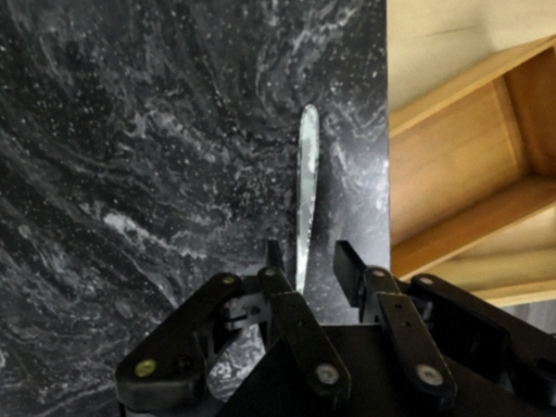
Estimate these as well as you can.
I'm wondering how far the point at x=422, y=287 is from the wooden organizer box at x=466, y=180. ~27.5 cm
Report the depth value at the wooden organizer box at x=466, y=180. ~33.3 cm
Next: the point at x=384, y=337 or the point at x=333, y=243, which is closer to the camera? The point at x=384, y=337
